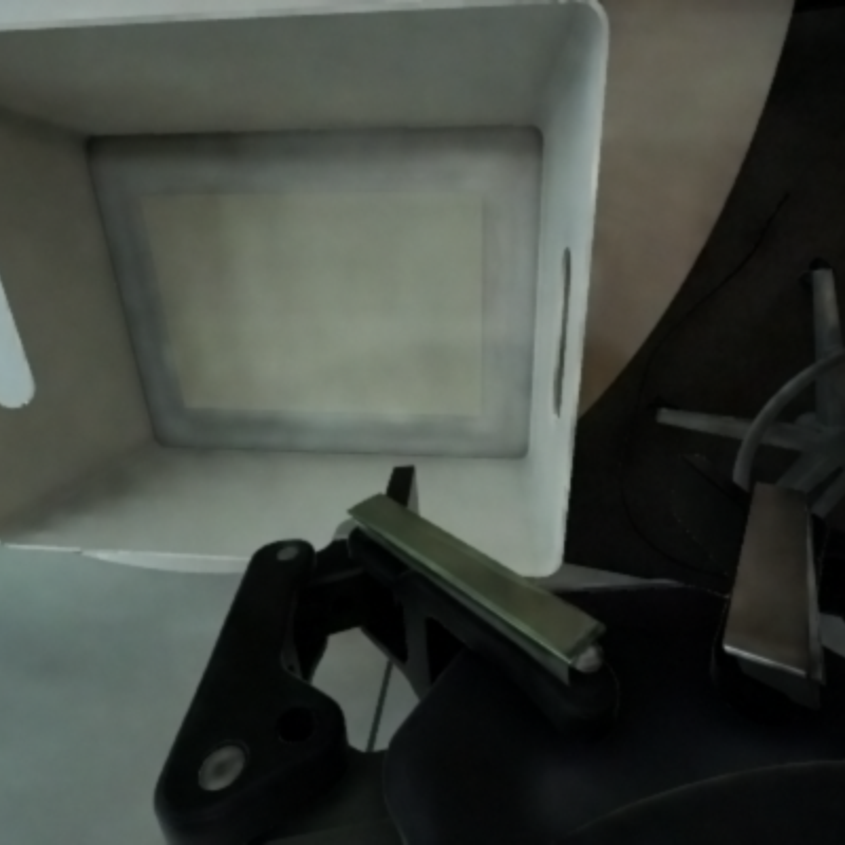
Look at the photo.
Lining up with the spot at pixel (121, 472) — what's the left/right and up/down move for the gripper, in centimeters? Use signs: + is left and up. [+30.9, -10.3]
Distance from the end of the fingers to the white box near (233, 362), please. (in centimeters) 33.0
Estimate the camera's range to the spot at pixel (750, 34). (in centimeters) 31.1
Relative to my fingertips, how far to the side is the spot at pixel (484, 1), in centimeters? Positive means left. +1.7
The spot at pixel (750, 34) sideways from the fingers: how far, in centimeters? Count left as positive. -17.0
End effector frame, image vertical: up or down toward the spot at pixel (484, 1)? up
tcp to the spot at pixel (484, 1) along the approach axis, how far
(in centimeters) 7.9
